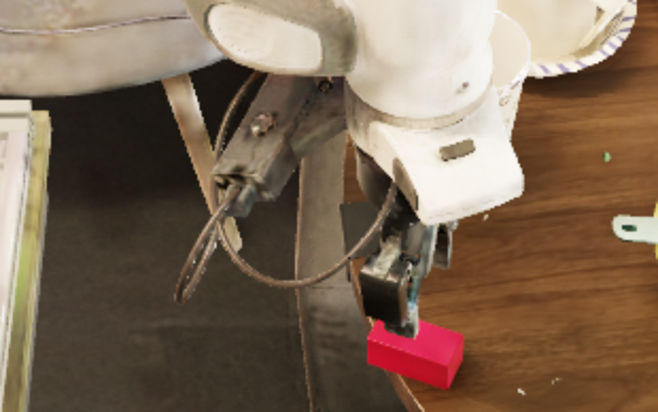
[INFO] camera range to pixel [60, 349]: 2.88 m.
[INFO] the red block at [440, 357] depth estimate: 1.56 m.
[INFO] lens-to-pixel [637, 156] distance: 1.71 m.
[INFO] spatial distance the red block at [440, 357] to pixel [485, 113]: 0.26 m.
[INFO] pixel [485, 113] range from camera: 1.35 m.
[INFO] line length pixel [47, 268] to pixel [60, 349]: 0.13 m.
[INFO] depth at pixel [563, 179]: 1.69 m.
